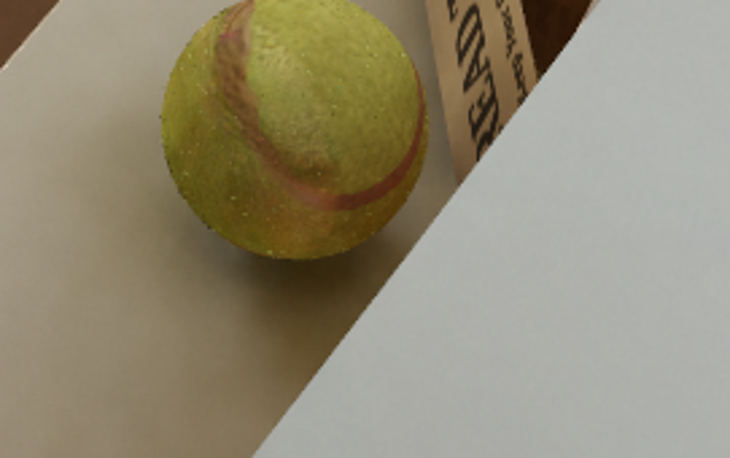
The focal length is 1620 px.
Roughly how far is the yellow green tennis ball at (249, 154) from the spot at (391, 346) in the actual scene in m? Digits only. 0.130
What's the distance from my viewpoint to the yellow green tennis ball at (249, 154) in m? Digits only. 0.354
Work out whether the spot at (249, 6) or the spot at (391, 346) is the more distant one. spot at (249, 6)
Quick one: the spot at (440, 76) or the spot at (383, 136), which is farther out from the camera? spot at (440, 76)
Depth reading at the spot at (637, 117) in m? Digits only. 0.270
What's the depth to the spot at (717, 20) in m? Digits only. 0.288
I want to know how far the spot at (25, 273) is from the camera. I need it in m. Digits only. 0.383
